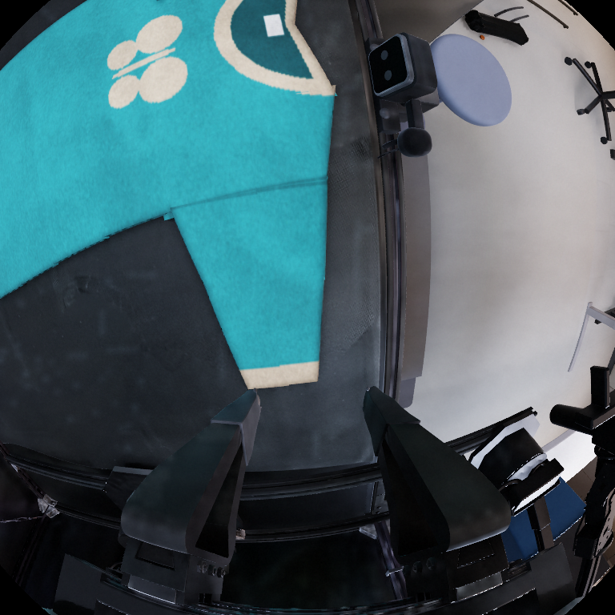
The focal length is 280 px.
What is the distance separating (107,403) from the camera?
243 mm

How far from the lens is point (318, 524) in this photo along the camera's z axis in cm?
37.3

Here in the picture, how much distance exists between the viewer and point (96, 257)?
7.43 inches

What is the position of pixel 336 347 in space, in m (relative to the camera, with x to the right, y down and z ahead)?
(0.026, 0.036, 0.244)

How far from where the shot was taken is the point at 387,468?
9.2cm

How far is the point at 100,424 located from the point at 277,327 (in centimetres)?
26.7

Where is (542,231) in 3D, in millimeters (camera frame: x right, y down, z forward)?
(1226, -395, 1036)

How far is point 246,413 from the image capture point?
0.331 feet

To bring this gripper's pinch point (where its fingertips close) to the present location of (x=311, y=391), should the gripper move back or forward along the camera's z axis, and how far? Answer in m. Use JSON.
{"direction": "forward", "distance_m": 0.137}

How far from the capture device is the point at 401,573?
26.1 centimetres

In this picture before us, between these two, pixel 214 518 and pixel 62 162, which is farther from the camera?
pixel 62 162

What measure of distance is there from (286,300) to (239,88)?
0.171m

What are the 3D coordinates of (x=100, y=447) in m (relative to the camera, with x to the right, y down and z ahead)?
(-0.282, 0.190, 0.267)

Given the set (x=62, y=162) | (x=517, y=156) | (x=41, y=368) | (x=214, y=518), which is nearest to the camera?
(x=214, y=518)

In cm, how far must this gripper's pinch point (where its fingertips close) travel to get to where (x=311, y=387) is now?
14.0

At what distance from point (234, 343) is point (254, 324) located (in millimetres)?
25

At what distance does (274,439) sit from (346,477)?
113mm

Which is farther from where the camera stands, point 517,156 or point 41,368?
point 517,156

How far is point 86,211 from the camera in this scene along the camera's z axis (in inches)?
6.65

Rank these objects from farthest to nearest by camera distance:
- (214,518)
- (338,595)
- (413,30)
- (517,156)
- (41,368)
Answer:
1. (517,156)
2. (413,30)
3. (338,595)
4. (41,368)
5. (214,518)

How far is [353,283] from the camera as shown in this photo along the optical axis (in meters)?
0.223

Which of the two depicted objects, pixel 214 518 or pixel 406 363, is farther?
pixel 406 363

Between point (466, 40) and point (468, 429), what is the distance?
1.939m

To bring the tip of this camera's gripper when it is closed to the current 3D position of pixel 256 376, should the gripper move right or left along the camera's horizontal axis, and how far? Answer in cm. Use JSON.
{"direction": "left", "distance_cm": 4.8}

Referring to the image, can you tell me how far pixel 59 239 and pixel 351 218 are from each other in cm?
25.9

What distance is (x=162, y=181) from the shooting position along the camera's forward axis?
172mm

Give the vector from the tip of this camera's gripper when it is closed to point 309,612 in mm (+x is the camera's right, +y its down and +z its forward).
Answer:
(-1, 55, -74)
